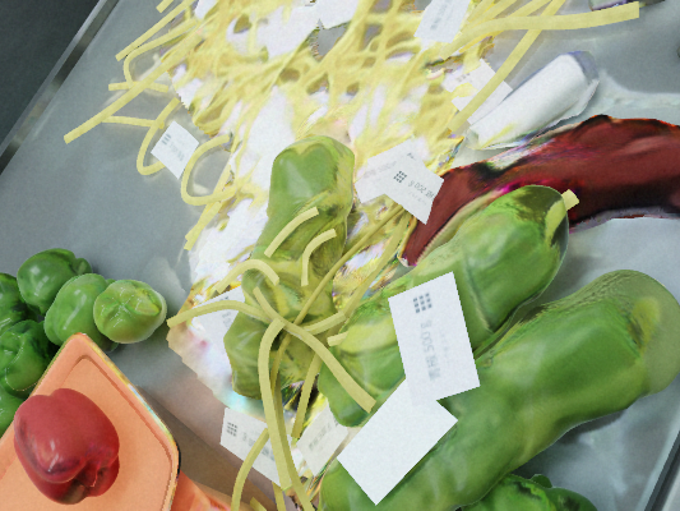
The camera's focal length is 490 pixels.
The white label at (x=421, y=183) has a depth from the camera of 17.6 inches.
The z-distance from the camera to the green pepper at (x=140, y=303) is 20.0 inches.
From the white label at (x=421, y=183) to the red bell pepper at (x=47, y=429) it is 14.2 inches.
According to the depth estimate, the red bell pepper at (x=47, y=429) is 14.0 inches from the camera.
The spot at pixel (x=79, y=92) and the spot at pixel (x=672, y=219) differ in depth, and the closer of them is the spot at pixel (x=672, y=219).
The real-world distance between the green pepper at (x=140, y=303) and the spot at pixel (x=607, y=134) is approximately 18.2 inches.
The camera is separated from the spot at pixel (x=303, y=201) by 17.8 inches.
